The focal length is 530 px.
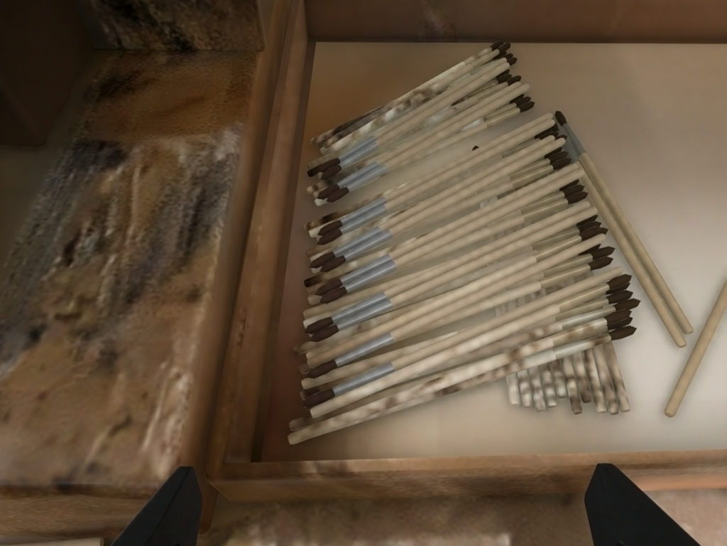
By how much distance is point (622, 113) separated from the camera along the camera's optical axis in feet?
1.399

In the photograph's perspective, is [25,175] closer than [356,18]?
Yes

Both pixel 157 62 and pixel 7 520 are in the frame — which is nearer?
pixel 7 520

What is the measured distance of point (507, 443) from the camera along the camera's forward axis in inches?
10.86

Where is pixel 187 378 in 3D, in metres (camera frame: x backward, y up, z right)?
(-0.217, -0.044, -0.073)

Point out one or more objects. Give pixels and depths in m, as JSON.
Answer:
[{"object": "small paintbrush", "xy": [412, 143], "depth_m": 0.390}, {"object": "wooden tray", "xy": [311, 483], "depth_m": 0.232}]

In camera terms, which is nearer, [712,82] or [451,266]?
[451,266]

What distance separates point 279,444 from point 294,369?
0.043 meters

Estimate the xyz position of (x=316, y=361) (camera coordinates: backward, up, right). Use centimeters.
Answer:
(-29.1, -4.9, -2.6)

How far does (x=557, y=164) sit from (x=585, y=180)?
0.92 inches

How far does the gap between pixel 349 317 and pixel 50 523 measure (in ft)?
0.569

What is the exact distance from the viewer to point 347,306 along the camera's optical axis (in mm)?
316

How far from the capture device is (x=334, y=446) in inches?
10.85

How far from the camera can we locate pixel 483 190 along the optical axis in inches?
14.36

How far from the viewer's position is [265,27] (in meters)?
0.348

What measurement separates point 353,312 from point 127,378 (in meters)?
0.132

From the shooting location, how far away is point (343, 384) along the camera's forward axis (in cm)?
28.3

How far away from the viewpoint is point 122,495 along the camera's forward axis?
0.637ft
